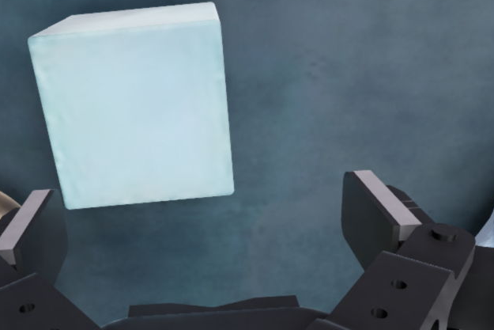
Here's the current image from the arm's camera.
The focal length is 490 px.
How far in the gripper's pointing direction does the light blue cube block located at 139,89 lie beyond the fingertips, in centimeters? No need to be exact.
4 cm

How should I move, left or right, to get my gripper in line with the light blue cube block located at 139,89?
left

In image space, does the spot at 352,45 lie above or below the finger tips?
above

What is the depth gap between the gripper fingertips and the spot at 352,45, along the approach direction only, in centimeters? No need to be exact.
11 cm

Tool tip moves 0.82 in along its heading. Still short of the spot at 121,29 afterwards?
yes

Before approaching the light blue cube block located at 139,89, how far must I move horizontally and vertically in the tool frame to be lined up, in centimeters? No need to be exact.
2 cm left / 3 cm up

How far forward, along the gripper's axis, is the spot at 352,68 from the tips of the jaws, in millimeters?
108 mm

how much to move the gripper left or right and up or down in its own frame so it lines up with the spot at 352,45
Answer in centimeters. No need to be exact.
8 cm right / 3 cm up

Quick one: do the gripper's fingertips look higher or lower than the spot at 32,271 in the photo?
higher

